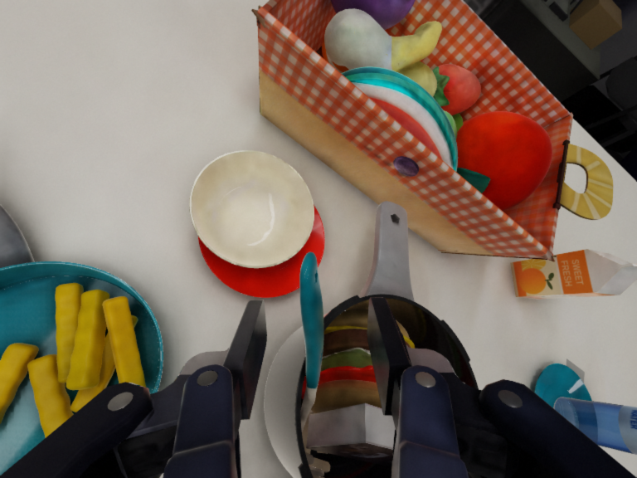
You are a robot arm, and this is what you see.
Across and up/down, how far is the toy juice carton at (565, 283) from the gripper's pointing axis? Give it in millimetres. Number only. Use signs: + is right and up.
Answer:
(241, -70)
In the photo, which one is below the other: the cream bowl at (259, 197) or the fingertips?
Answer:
the fingertips
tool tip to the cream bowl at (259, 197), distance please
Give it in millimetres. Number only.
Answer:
135
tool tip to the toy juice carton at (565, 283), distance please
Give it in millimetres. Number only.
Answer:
294
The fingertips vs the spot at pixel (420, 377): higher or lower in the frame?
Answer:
higher
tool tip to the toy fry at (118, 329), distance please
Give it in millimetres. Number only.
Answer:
116
